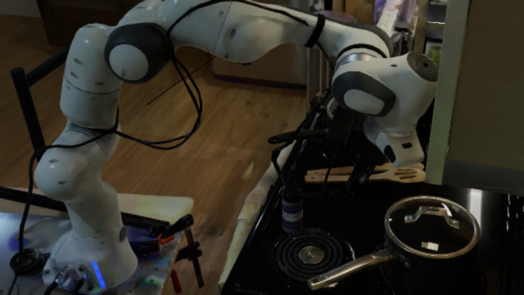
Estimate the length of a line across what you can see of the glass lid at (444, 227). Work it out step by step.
Physical size ≈ 17.7 cm
Edges: (384, 227), (478, 227)
Size in the image = 478 - 384 = 94 px
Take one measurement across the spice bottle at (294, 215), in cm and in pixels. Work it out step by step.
Physical size ≈ 4.4 cm
Edges: (282, 215), (302, 215)
Size in the image = 302 - 282 = 20 px
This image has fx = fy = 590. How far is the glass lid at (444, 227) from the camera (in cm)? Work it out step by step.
Distance from the camera = focal length * physical size / size in the image = 590 * 17.7 / 94 = 111.1 cm
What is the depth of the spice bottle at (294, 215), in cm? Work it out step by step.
Distance from the camera = focal length * physical size / size in the image = 590 * 4.4 / 20 = 129.8 cm
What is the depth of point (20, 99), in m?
1.554
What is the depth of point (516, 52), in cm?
49.9
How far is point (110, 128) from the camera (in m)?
1.205
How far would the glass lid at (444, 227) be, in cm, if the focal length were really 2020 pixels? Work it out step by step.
Distance from the camera = focal length * physical size / size in the image = 2020 * 17.7 / 94 = 380.4 cm
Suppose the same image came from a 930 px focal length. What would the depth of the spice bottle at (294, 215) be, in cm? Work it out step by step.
Distance from the camera = focal length * physical size / size in the image = 930 * 4.4 / 20 = 204.6 cm
